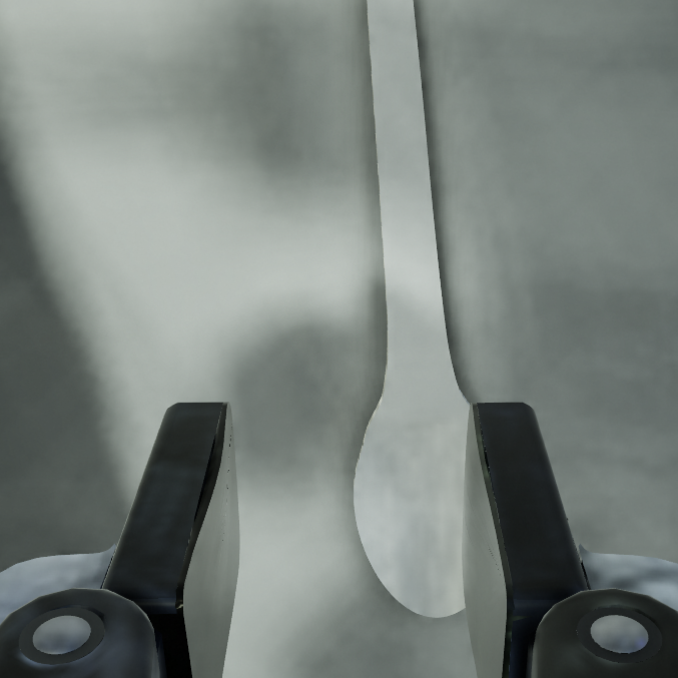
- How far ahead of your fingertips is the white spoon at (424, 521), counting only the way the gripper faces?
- 9.9 cm.
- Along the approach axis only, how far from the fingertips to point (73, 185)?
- 10.7 cm.
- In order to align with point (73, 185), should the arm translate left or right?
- Left.
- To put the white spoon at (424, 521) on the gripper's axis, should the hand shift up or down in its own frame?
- Down.
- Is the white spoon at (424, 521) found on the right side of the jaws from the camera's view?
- Yes.
